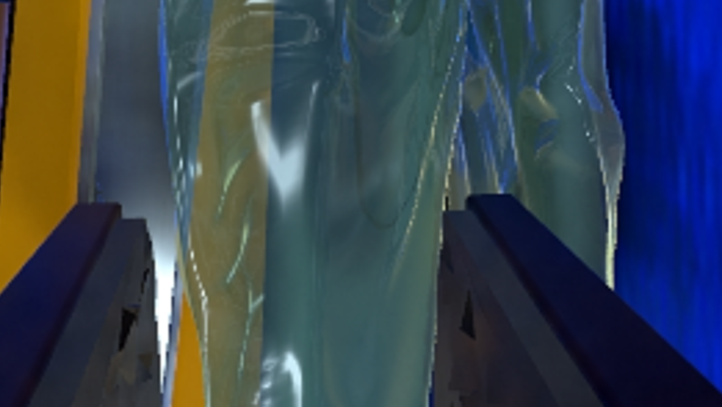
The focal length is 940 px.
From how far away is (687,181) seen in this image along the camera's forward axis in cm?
8.0

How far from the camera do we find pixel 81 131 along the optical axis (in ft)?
0.29

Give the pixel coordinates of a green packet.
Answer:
[330, 347]

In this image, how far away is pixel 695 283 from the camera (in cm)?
8.2

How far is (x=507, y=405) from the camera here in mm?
51

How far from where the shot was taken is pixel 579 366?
46 mm

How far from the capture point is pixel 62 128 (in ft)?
0.28
